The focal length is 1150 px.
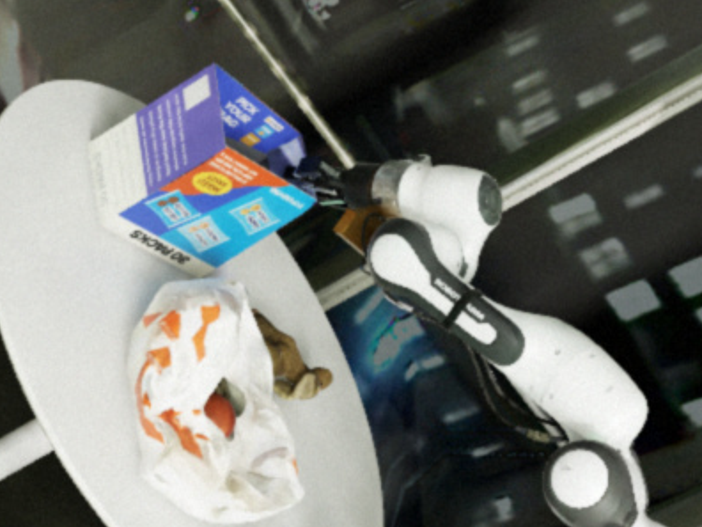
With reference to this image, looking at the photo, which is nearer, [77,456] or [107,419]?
[77,456]

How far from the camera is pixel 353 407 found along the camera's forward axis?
2.082 m

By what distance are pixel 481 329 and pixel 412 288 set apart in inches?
4.31

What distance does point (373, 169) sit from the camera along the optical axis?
166.8cm

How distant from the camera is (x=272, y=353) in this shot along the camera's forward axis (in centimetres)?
177.8

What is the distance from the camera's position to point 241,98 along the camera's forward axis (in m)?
1.704

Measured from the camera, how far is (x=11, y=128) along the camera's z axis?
155.0cm

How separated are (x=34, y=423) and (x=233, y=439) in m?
0.400

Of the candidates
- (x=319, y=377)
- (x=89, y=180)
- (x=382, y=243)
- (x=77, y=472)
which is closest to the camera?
(x=77, y=472)

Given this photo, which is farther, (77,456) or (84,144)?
(84,144)

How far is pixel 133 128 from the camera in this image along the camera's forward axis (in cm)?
166.5

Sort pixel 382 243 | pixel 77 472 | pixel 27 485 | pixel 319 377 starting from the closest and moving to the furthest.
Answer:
pixel 77 472
pixel 382 243
pixel 319 377
pixel 27 485

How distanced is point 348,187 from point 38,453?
667 mm

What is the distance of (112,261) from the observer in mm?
1608

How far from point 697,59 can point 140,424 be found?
2.235 m

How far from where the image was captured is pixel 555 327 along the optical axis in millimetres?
1483

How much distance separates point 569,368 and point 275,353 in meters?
0.516

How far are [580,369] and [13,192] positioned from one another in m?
0.753

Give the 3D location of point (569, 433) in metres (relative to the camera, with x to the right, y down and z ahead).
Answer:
(0.278, 0.216, 1.458)

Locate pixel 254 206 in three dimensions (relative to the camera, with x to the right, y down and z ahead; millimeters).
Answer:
(-141, -83, 1691)

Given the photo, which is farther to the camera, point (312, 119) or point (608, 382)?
point (312, 119)

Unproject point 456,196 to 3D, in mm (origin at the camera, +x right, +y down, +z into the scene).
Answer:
(144, -92, 1564)

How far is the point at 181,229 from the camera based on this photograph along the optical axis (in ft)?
5.526
